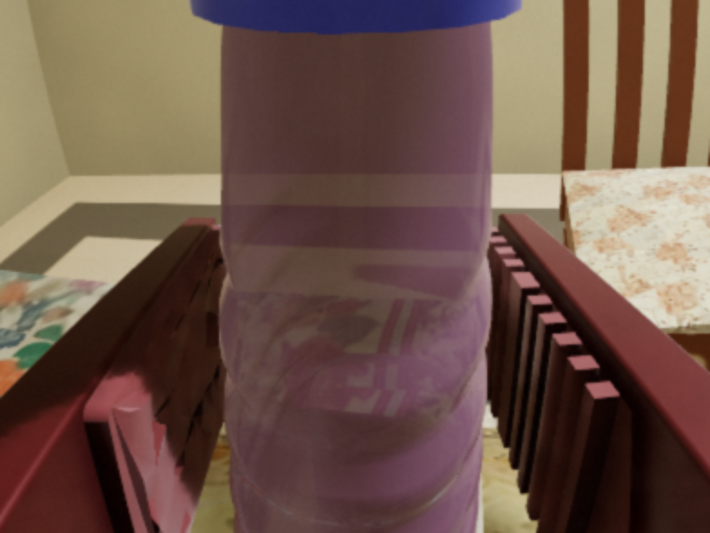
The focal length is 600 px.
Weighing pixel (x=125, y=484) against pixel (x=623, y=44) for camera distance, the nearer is pixel (x=125, y=484).
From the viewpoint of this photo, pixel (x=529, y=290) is 57 millimeters away.
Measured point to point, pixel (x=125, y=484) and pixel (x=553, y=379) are 34 millimeters apart.
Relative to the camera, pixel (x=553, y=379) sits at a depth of 47 millimeters.
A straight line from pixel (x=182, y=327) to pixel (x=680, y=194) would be 1092 millimeters long.
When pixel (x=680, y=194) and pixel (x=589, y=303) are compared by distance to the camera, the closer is pixel (x=589, y=303).
